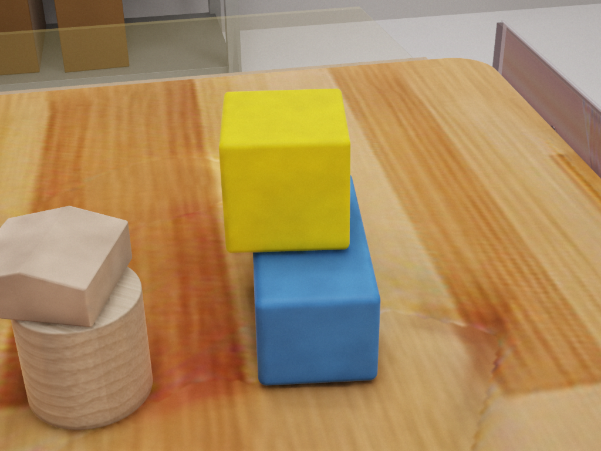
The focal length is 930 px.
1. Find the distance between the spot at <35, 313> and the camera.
about 205 mm
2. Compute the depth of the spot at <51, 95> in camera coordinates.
about 390 mm
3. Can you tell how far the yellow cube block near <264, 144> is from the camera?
about 218 mm
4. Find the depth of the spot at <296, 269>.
about 228 mm
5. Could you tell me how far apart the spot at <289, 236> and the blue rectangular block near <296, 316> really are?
about 22 mm
